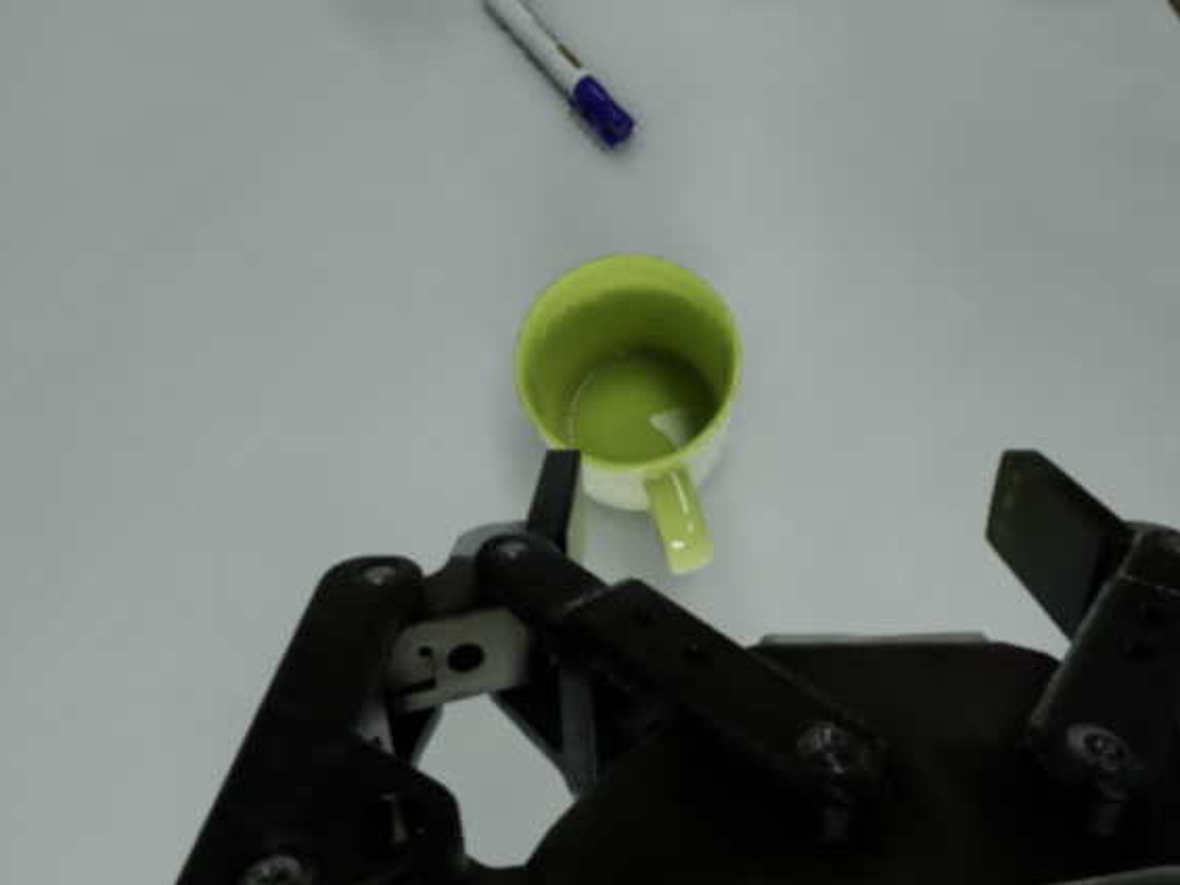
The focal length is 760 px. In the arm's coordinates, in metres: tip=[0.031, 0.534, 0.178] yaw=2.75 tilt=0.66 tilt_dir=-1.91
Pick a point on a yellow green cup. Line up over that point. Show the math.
Yellow green cup: pixel (591, 360)
Spot straight below the gripper: (725, 555)
Gap right in the picture ≈ -0.064 m
Gap up in the picture ≈ 0.095 m
Picture right, in the arm's axes = (cos(yaw), sin(yaw)) = (cos(2.75), sin(2.75)) = (-0.924, 0.382)
Picture up, in the arm's axes = (-sin(yaw), cos(yaw)) = (-0.382, -0.924)
Move = gap right × picture right + gap up × picture up = -0.064 × (-0.924, 0.382) + 0.095 × (-0.382, -0.924) = (0.023, -0.112) m
Target = tip + move = (0.031, 0.534) + (0.023, -0.112) = (0.054, 0.422) m
Length of the move = √(0.023² + (-0.112)²) = 0.114 m
Lined up before the move (within 0.02 m)? 0.114 ≥ 0.02, so no
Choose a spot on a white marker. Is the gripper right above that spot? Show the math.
White marker: pixel (515, 9)
Spot straight below the gripper: (725, 555)
Gap right in the picture ≈ -0.107 m
Gap up in the picture ≈ 0.299 m
Picture right, in the arm's axes = (cos(yaw), sin(yaw)) = (cos(2.75), sin(2.75)) = (-0.924, 0.382)
Picture up, in the arm's axes = (-sin(yaw), cos(yaw)) = (-0.382, -0.924)
Move = gap right × picture right + gap up × picture up = -0.107 × (-0.924, 0.382) + 0.299 × (-0.382, -0.924) = (-0.015, -0.317) m
Target = tip + move = (0.031, 0.534) + (-0.015, -0.317) = (0.016, 0.217) m
Length of the move = √((-0.015)² + (-0.317)²) = 0.317 m
Lined up (within 0.02 m)? 0.317 ≥ 0.02, so no
